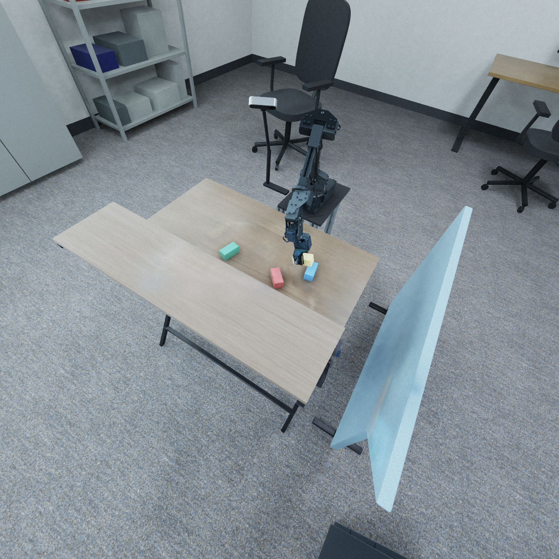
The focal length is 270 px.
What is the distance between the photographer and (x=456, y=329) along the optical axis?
5.531 feet

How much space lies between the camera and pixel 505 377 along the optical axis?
1528 mm

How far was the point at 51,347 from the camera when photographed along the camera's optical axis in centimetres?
144.0

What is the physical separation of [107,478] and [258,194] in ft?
6.685

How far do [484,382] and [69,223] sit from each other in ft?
9.382

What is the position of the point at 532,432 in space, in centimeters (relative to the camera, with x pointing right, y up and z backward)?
(126.6, -76.5, -136.9)

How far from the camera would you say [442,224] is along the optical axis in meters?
2.274

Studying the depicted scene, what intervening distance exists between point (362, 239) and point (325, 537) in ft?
5.688

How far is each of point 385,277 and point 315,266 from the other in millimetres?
1169

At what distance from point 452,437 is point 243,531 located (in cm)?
103.9

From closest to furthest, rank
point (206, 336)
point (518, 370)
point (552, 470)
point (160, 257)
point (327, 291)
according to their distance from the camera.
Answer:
point (206, 336) < point (160, 257) < point (327, 291) < point (552, 470) < point (518, 370)

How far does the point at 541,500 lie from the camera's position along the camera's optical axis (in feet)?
3.950

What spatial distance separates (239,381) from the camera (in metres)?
1.410

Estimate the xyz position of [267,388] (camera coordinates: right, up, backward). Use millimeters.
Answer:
(-59, -556, -1400)

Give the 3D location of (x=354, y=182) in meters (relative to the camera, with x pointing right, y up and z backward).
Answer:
(0.697, 0.905, -2.543)

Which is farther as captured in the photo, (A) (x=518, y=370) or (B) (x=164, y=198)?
(B) (x=164, y=198)

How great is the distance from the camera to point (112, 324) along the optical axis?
1541 mm

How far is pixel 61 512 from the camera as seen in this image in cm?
106.7

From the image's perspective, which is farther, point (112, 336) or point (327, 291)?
point (112, 336)

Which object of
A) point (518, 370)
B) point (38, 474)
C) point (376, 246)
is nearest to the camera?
point (38, 474)

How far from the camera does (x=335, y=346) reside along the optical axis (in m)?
0.629

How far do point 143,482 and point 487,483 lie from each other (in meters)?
1.505

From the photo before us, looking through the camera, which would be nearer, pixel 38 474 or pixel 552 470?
pixel 38 474
